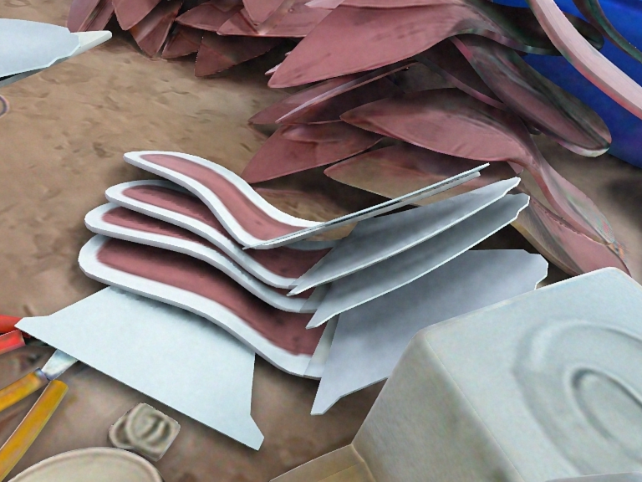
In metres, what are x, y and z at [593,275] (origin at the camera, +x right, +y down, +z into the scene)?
(0.104, 0.013, 0.183)

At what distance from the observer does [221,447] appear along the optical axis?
0.22 metres

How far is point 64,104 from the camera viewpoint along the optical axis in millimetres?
404

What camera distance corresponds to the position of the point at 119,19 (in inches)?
18.73

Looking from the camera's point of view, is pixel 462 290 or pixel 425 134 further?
pixel 425 134

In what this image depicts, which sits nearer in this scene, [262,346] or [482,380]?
[482,380]

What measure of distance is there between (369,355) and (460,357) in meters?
0.10

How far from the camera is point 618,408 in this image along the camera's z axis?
0.453 ft

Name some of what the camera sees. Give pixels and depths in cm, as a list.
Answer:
- insole (217,192): 31.0 cm

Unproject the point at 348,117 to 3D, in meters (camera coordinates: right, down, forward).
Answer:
(0.019, -0.089, 0.336)

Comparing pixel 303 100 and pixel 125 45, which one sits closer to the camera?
pixel 303 100

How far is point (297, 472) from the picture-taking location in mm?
181

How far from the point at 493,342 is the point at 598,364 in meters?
0.03

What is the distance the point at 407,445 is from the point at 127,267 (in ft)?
0.63

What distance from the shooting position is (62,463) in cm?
19.2

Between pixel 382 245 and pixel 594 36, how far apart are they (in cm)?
24.7

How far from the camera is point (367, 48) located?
0.29 meters

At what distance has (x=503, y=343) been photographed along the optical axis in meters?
0.15
